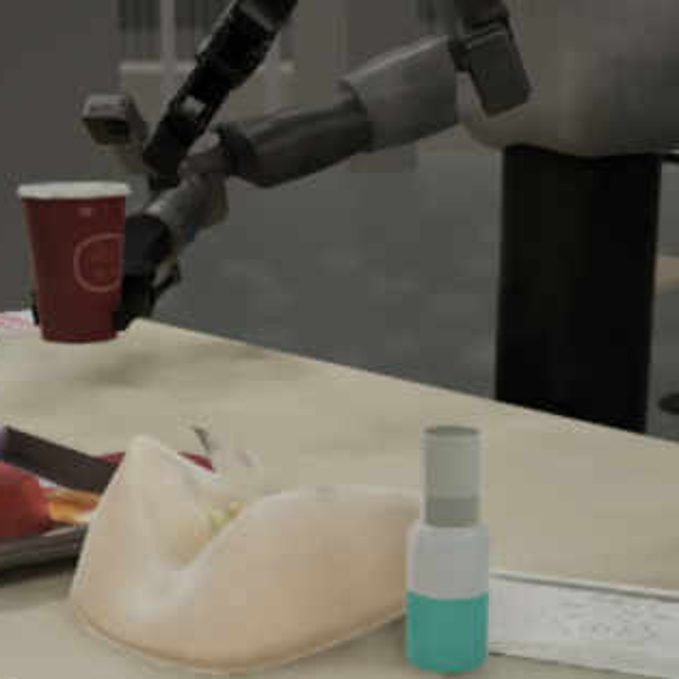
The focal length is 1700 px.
Before I do anything, I need to know how wide the red paper cup near (70, 293) is. Use cm. Number only. 7.0
Give the 3D distance separating the white paper near (608, 613) and the red paper cup near (70, 293). Use cm. Number only. 68.8
Nearer to camera: the white paper near (608, 613), or the red paper cup near (70, 293)? white paper
How much does the red paper cup near (70, 293) measure along its longest side (cm)? Number only. 11.6
